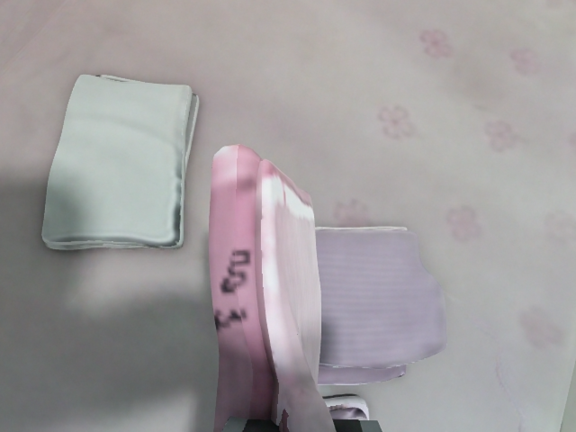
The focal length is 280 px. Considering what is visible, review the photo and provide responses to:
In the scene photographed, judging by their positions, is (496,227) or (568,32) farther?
(568,32)

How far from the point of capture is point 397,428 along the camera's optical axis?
309 mm

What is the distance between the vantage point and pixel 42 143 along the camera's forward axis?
0.30 meters

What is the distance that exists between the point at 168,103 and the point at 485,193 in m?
0.41

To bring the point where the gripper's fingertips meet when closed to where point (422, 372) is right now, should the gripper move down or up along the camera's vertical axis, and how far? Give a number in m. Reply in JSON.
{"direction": "down", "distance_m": 0.121}

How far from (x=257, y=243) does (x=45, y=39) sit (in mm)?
389

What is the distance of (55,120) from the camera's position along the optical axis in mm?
305

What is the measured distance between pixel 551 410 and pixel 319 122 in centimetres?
46.9

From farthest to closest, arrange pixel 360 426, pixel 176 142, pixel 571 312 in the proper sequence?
pixel 571 312 → pixel 176 142 → pixel 360 426

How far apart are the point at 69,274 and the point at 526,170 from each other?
578mm

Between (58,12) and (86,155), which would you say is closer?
(86,155)

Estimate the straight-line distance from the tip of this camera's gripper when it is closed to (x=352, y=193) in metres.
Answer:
0.29

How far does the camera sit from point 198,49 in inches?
13.43

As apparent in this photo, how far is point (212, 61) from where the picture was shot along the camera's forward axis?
0.34 meters

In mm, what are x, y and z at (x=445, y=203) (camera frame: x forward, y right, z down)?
(362, 209, -16)

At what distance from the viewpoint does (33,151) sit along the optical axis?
29.7cm

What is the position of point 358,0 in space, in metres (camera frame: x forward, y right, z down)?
(0.389, 0.100, -0.300)

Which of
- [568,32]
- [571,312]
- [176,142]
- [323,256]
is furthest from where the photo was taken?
[568,32]

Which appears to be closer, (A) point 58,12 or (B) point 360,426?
(B) point 360,426

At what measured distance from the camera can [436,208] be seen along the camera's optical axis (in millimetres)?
359

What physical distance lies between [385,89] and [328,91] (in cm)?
8.2

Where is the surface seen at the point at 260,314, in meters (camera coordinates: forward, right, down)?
(0.079, -0.007, 0.027)

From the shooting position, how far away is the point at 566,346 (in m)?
0.36

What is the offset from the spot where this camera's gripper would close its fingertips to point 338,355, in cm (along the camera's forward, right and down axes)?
(17.6, 4.2, 6.3)

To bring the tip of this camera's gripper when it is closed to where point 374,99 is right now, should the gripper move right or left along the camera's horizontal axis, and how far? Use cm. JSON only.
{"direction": "right", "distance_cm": 11.2}

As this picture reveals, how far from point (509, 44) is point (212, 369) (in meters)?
0.61

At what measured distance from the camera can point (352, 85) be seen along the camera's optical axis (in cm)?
36.7
